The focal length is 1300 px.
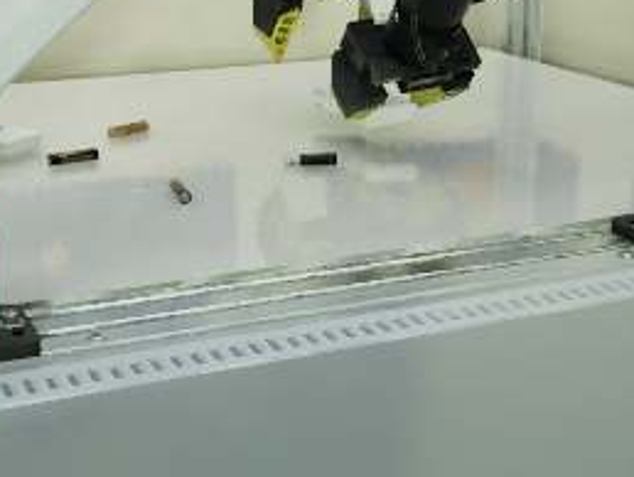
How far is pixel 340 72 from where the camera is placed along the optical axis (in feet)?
3.628

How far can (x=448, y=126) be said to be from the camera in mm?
1237

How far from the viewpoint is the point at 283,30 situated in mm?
1201

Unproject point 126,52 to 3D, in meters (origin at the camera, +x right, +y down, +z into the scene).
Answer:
(-0.222, -0.217, 1.512)

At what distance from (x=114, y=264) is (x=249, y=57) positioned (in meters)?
0.769

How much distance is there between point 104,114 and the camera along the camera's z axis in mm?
1293

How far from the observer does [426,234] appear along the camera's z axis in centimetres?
90.6

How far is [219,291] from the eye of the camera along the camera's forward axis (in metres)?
0.802

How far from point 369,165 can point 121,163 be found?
21.0 centimetres

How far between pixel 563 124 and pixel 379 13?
0.256 m

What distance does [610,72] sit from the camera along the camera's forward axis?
156.7cm

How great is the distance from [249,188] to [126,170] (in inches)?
4.66

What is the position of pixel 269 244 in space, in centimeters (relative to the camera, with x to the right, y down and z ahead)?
(-3.3, 0.4, 88.5)

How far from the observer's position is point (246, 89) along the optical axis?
1.415 meters

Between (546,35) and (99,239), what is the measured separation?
94.1cm

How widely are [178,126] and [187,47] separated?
326mm

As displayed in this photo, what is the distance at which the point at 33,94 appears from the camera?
4.562 ft

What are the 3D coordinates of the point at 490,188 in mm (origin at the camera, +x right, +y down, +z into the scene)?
(137, -40, 1024)
